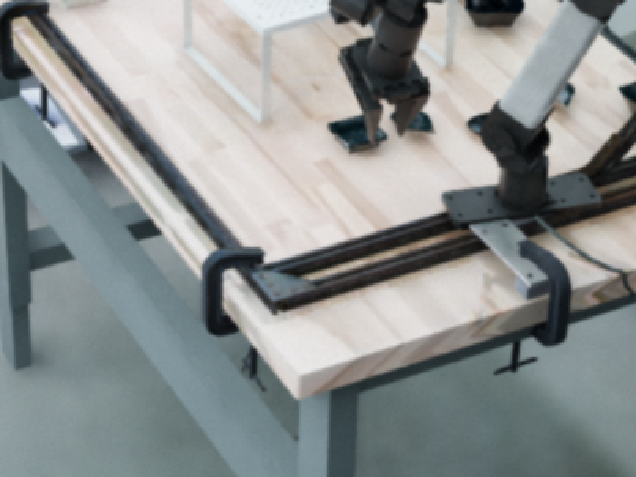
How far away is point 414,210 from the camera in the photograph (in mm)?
3051

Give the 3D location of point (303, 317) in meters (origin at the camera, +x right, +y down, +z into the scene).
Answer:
(-0.018, 0.096, 2.861)

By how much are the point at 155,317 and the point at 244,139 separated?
1.034 ft

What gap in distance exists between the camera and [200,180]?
10.153ft

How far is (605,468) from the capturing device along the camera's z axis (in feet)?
12.869

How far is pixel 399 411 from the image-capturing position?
4027 millimetres

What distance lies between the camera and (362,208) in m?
3.051

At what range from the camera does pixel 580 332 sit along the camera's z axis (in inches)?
166.01

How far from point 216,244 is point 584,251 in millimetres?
468

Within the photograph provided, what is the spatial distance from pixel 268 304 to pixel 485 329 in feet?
0.881

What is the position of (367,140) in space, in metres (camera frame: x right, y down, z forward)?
(0.067, -0.132, 3.165)

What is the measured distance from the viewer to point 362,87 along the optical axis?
3.033m

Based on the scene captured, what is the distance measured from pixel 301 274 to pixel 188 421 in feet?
3.674

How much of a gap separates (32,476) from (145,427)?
0.220 meters

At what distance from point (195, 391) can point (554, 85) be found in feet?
2.335

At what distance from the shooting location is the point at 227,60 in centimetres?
334.0

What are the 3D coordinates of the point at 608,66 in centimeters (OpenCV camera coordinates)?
(41.5, -24.5, 335.1)

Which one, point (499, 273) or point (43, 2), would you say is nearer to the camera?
point (499, 273)

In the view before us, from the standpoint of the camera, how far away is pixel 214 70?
331.2 cm
